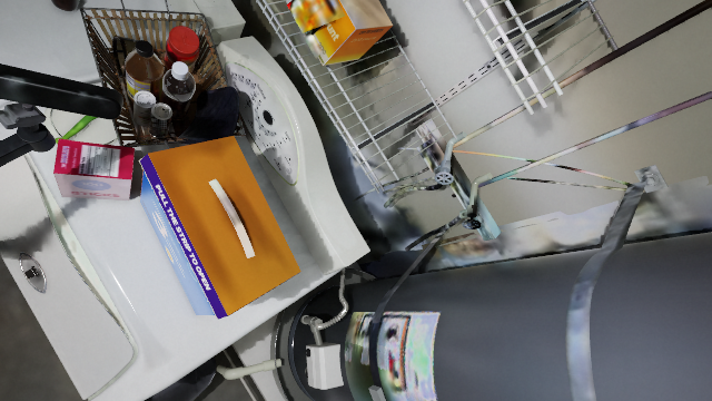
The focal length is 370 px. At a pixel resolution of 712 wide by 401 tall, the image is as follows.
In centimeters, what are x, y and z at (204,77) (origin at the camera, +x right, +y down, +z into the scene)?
(-38.4, -31.1, 94.5)

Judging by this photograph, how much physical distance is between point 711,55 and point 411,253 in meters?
0.984

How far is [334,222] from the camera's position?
3.243 ft

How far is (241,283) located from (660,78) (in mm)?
799

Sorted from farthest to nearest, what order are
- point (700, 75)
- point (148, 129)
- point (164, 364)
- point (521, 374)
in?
1. point (148, 129)
2. point (164, 364)
3. point (700, 75)
4. point (521, 374)

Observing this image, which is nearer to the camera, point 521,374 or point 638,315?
point 638,315

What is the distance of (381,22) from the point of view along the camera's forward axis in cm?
73.4

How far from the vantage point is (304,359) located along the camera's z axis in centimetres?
126.2

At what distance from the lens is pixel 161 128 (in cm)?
83.1

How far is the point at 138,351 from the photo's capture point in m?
0.775

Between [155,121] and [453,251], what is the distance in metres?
0.932

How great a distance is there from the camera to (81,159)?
67.8 cm

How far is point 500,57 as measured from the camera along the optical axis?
49.7cm

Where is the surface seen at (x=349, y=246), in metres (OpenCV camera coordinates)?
(-0.016, 0.122, 0.989)

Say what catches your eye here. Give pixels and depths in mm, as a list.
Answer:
- detergent box (247, 251): 632 mm
- slatted basket (139, 136): 853 mm
- white appliance (25, 231): 760 mm

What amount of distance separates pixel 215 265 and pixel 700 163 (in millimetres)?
863

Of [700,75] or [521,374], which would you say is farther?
[700,75]

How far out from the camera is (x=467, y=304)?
2.374 feet
